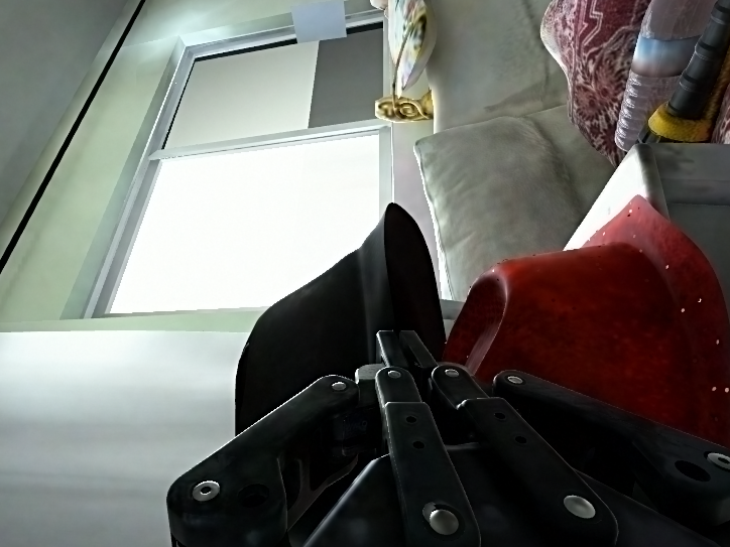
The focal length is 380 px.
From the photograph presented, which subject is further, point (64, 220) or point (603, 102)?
point (64, 220)

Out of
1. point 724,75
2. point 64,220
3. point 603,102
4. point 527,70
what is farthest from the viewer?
point 64,220

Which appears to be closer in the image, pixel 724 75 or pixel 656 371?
pixel 656 371

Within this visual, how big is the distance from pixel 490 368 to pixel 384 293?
0.067m

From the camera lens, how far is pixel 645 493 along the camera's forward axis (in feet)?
0.293

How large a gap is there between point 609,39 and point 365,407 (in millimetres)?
581

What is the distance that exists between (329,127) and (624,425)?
4.893 feet

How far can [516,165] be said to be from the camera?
694 mm

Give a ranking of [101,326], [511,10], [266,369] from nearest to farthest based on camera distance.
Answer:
1. [266,369]
2. [511,10]
3. [101,326]

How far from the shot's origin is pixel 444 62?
3.254 feet

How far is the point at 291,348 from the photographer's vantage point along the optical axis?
8.97 inches

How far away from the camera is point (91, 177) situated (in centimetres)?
145.4

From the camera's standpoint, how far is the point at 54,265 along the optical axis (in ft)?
4.154

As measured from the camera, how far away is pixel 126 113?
63.76 inches

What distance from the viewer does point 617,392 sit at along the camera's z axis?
0.554 feet

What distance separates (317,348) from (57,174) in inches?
72.12

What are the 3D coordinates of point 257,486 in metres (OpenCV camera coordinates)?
(-0.022, 0.043, 0.076)

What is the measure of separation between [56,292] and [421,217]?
1193 mm

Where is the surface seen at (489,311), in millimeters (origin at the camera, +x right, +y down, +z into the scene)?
(84, 26, 261)

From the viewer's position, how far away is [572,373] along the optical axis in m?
0.175

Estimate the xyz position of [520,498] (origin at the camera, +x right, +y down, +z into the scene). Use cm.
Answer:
(3.0, 4.4, 7.6)

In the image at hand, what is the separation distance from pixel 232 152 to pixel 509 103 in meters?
1.105
